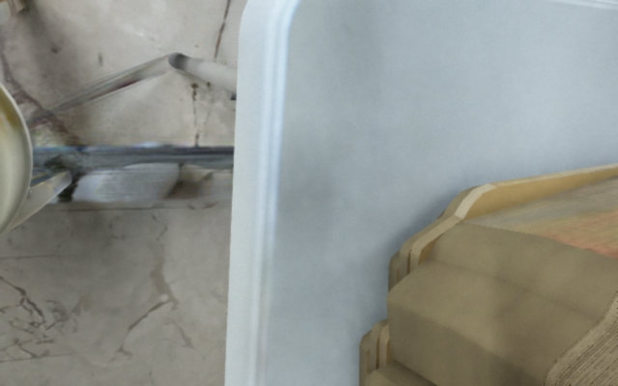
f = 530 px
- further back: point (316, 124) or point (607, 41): point (607, 41)
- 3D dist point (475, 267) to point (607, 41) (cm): 16.5
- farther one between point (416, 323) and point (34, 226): point (34, 226)
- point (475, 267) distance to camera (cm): 23.5
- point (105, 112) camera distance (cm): 91.1
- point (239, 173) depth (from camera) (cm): 27.8
